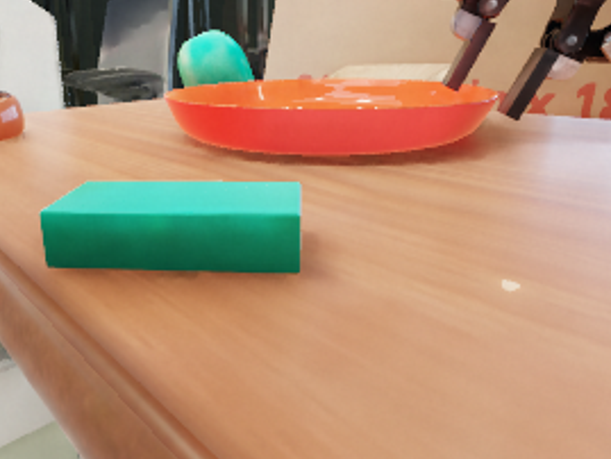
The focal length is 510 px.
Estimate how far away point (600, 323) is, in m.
0.093
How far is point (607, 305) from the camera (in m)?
0.099
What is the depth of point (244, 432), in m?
0.070
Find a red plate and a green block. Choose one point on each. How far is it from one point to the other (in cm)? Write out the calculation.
Red plate: at (241, 110), depth: about 22.4 cm
Green block: at (139, 214), depth: about 11.7 cm
Gap in the image plane: about 4.5 cm
Depth gap = 22.4 - 11.7 = 10.7 cm
Straight-line distance = sqrt(gap in the image plane^2 + depth gap^2) = sqrt(4.5^2 + 10.7^2) = 11.6 cm
